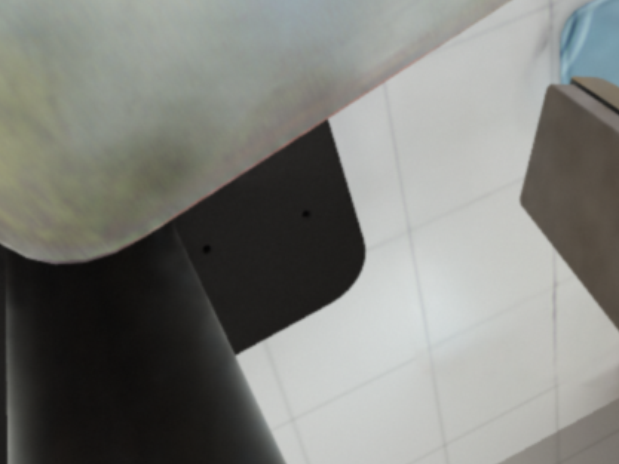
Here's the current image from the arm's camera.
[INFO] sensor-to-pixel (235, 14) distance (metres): 0.148
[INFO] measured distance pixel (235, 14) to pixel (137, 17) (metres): 0.023
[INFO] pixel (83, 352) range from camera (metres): 0.380
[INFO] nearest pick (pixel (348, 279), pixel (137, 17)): pixel (137, 17)
